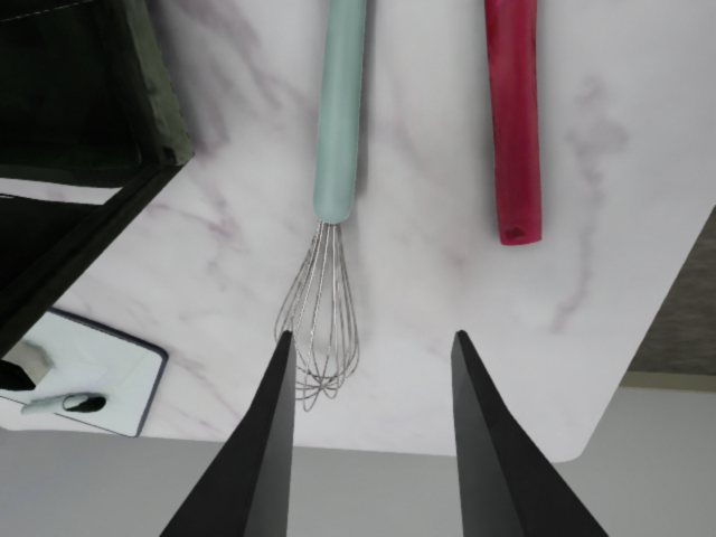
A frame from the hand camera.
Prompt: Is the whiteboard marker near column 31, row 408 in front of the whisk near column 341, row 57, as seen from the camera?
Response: no

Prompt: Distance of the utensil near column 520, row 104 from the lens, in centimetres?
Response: The utensil near column 520, row 104 sits about 17 cm away.

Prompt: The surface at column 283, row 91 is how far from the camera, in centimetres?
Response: It's about 19 cm away.

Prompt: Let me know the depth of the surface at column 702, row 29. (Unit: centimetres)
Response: 16 cm from the camera.

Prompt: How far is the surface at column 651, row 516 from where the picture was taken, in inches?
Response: Estimated at 41 in.

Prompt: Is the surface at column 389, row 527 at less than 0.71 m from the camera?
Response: no

